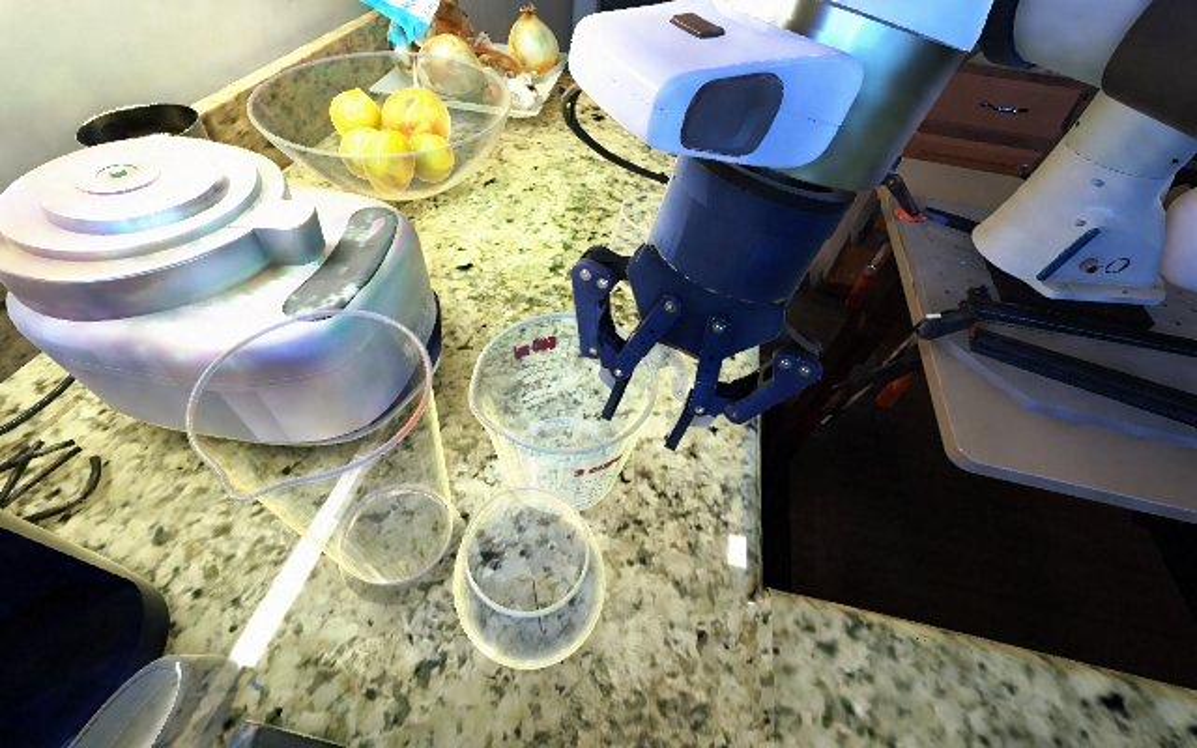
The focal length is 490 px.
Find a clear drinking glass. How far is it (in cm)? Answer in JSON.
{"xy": [543, 550], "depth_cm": 34.3}
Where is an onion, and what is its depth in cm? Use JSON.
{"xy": [539, 38], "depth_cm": 82.6}
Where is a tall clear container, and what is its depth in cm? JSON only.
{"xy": [313, 444], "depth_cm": 29.2}
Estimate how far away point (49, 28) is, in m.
0.41
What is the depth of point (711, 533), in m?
0.37
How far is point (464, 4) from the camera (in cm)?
109.0
